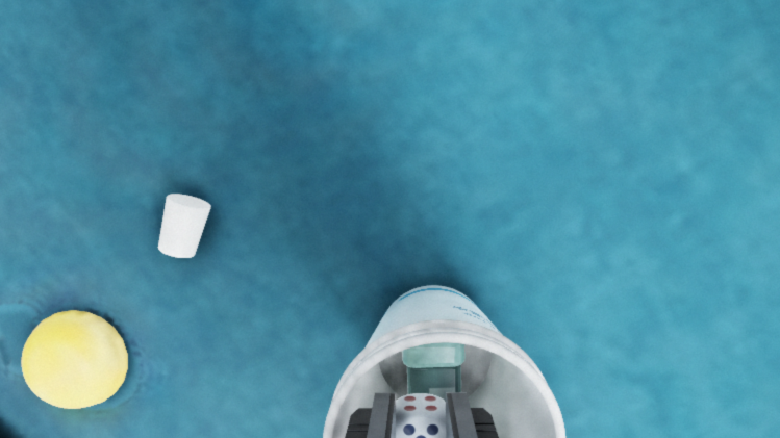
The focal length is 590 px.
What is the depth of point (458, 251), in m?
0.27
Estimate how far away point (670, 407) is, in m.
0.28
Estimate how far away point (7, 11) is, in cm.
25.7
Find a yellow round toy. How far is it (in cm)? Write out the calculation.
Location: (72, 342)
Endpoints: (74, 310), (74, 408)
Size in pixels = 408 - 310 = 98 px
True size ≈ 4.5 cm
Distance = focal length × true size / size in pixels = 590 × 4.5 / 98 = 27.1 cm
